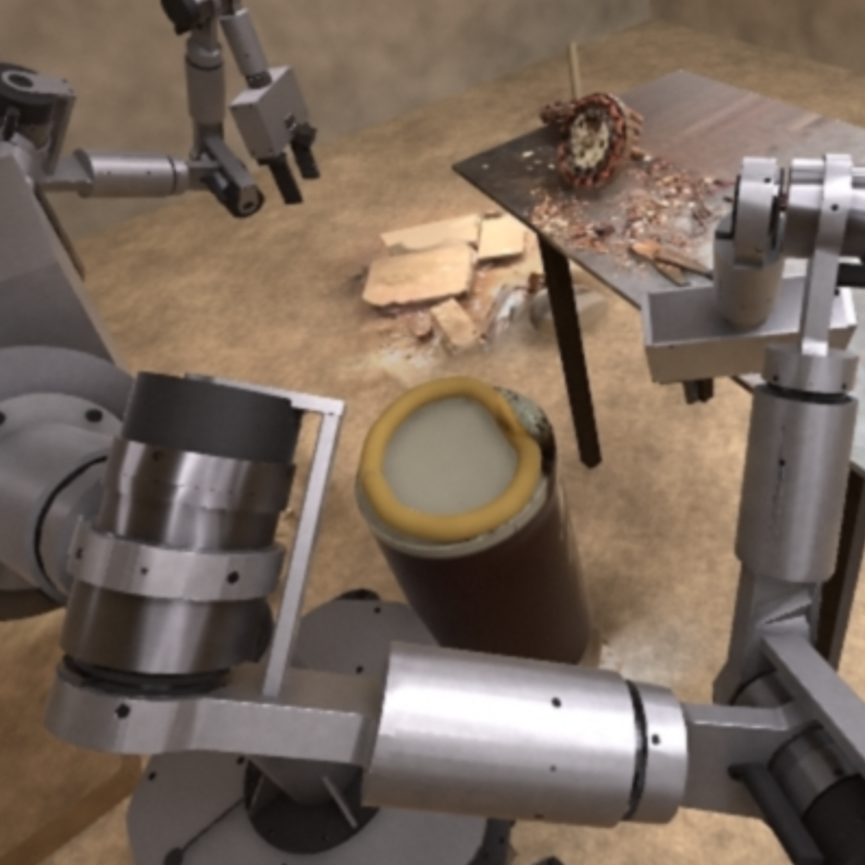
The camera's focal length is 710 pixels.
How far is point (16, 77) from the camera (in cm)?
82.4
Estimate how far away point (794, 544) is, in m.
0.370
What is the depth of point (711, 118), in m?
1.325
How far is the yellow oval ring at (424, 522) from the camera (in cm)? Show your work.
Physical size ≈ 28.1 cm
Edge pixels: (376, 513), (515, 415)
Size in the image = √((515 − 376)² + (513 − 415)²) = 170 px
Distance from the camera = focal length × physical size ÷ size in the image = 710 × 28.1 ÷ 170 = 117.4 cm
